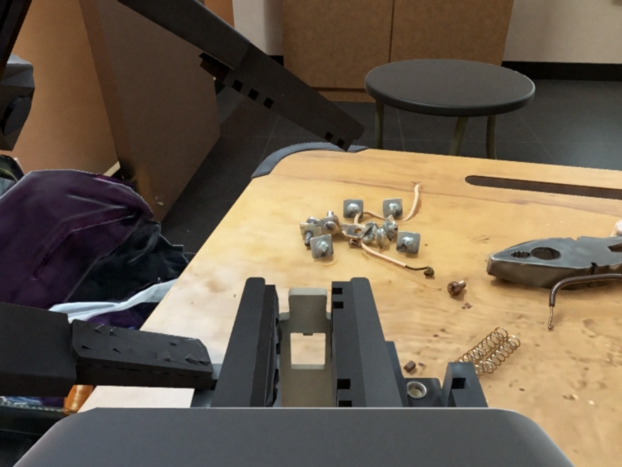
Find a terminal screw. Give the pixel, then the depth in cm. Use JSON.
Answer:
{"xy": [405, 243], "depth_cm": 28.7}

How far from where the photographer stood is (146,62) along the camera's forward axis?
1.480 m

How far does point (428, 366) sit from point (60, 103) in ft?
5.100

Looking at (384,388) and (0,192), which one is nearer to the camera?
(384,388)

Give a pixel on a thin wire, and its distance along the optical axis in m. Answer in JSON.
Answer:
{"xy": [431, 271], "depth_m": 0.272}

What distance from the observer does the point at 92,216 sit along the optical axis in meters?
1.004

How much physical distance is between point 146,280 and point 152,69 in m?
0.759

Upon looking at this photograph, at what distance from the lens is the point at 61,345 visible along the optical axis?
117 millimetres

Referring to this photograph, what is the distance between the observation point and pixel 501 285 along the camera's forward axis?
0.873 feet

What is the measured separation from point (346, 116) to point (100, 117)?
1.769 meters

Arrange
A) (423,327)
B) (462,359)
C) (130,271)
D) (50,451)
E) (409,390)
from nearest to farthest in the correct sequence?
(50,451) < (409,390) < (462,359) < (423,327) < (130,271)

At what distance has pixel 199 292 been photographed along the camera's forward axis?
0.265 m

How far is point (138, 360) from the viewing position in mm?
124

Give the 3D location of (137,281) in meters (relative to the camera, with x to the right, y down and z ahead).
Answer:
(-0.382, 0.106, 1.080)

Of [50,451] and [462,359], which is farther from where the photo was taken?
[462,359]

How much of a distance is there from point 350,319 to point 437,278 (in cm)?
19.7

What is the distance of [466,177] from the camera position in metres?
0.376

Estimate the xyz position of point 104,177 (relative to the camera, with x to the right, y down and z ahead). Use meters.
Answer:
(-0.476, -0.129, 1.130)

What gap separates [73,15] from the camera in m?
1.504
